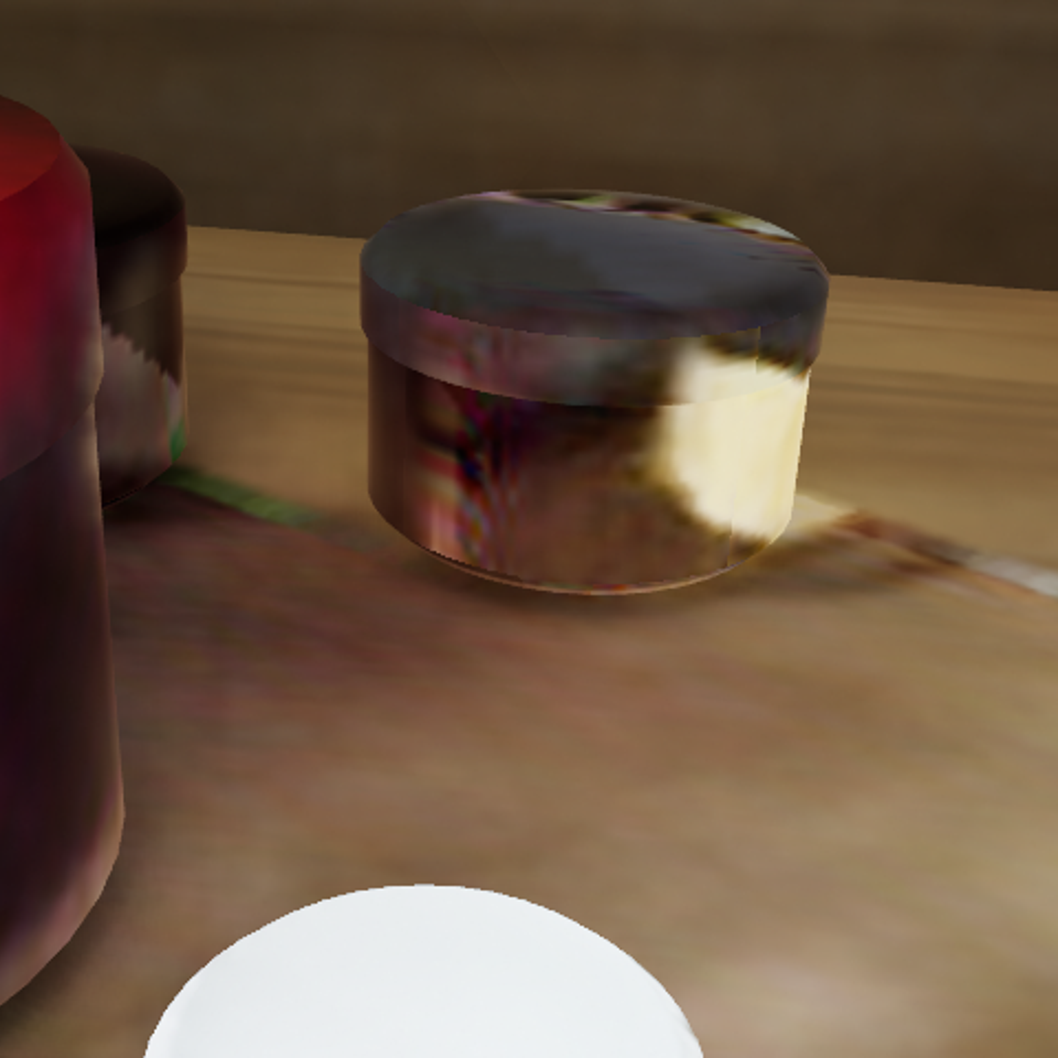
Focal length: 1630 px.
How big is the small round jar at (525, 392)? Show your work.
True size ≈ 5.4 cm
Opposite edges: (368, 392), (806, 392)
Size in pixels = 806 − 368 = 438 px
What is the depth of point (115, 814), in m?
0.144
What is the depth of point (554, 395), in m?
0.186
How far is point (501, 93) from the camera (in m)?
0.322
